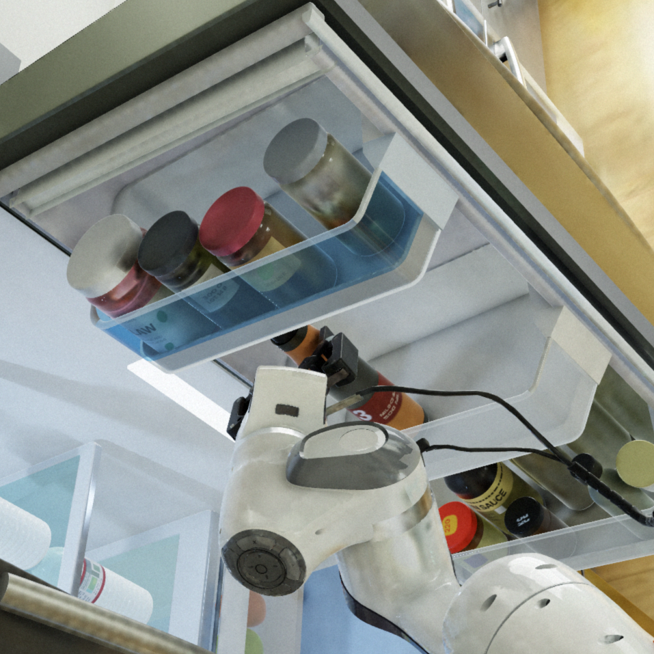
Give me the difference in range between the spot at (355, 652) and the spot at (87, 314), the first being farther. I need it in cm. Don't use digits.
Answer:
thirty-one centimetres
Give me the difference in range between the spot at (36, 392) and the spot at (136, 156), the first being farther. I need it in cm. Don't use digits.
Answer:
forty centimetres
Range to the spot at (379, 454), in cm? Don't use digits.
Answer:
one hundred six centimetres
Kindly provide the distance between the spot at (87, 314) and the spot at (379, 454). I need it in cm. Don't use digits.
Answer:
fifty-two centimetres
Measure the spot at (385, 152) to the spot at (136, 156), straight line. I need it in cm. Don't use digits.
Answer:
twenty-three centimetres
Could you tell me how far apart the spot at (355, 652) and the spot at (36, 392) really are, in cm? Don't use digits.
Answer:
fifty-six centimetres
Need depth of the spot at (456, 59) from the camera. I need it in cm. Don't use digits.
Answer:
one hundred seventeen centimetres
